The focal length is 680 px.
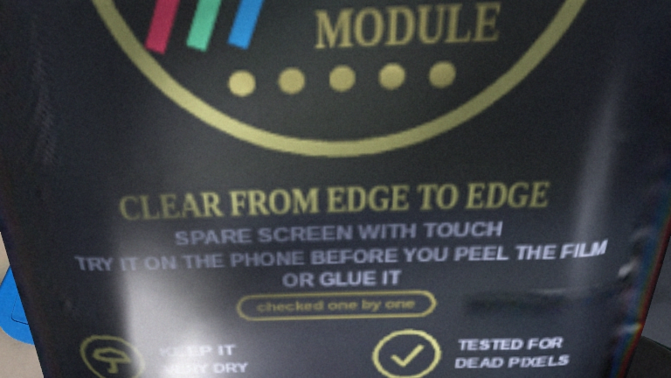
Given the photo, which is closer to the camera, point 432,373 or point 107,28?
point 107,28

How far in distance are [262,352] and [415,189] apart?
3.3 centimetres

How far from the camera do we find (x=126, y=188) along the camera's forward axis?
81 millimetres

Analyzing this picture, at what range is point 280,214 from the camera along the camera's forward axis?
0.272 feet

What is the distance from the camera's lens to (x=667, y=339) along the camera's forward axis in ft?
5.68

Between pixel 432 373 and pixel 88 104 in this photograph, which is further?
pixel 432 373

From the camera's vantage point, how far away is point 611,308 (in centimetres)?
9.3

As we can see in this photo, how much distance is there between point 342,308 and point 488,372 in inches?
0.94

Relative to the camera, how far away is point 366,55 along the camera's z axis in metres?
0.07

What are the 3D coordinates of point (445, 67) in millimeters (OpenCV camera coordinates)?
(12, -13, 74)

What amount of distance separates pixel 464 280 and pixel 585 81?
29 millimetres

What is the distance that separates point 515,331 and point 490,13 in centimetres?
4.4

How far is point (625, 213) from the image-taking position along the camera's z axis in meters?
0.09

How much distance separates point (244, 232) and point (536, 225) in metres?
0.04

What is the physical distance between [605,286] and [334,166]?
0.134ft

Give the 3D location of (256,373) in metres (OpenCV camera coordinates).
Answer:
(-0.011, 0.026, 0.096)

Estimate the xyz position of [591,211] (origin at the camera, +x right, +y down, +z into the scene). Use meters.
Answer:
(0.032, 0.003, 0.083)

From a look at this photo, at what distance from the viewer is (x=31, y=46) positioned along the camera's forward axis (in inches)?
2.87

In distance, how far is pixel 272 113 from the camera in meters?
0.08

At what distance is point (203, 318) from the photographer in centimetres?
9.1
